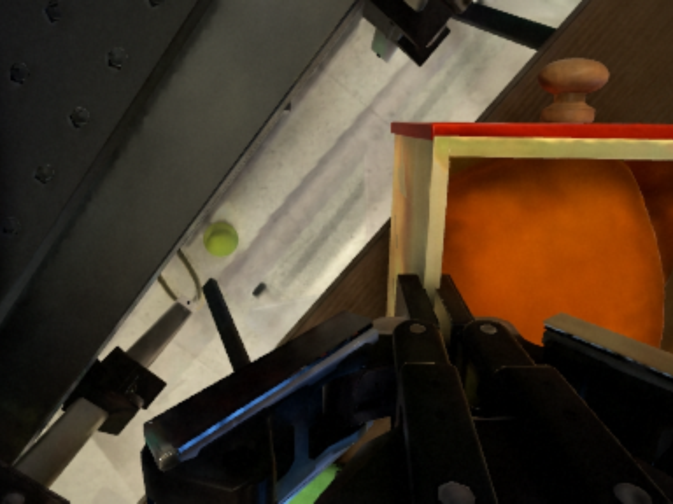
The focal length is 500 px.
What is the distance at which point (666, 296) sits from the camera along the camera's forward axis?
204 mm

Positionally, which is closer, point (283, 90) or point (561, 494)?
point (561, 494)

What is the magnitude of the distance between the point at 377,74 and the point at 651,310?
2.550ft

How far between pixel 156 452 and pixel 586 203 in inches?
6.35

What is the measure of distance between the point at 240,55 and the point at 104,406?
0.203 meters

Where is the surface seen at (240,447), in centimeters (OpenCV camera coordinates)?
(-1.6, 3.4, 8.5)

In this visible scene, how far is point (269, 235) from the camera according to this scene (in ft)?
3.157

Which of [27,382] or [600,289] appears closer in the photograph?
[600,289]

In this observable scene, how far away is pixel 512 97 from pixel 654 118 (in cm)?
6.7

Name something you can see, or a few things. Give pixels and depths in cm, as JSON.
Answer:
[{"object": "tennis ball", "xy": [214, 240], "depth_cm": 89.9}]

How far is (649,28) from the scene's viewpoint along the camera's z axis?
0.221 metres

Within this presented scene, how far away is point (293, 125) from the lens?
0.909m

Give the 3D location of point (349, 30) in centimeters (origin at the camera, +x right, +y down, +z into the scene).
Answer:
(2.3, -38.7, 86.7)

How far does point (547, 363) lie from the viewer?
0.121 m

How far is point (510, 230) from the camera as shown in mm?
177

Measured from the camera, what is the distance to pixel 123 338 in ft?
3.351

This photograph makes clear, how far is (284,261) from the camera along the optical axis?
3.201 ft

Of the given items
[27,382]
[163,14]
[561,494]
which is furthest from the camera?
[27,382]
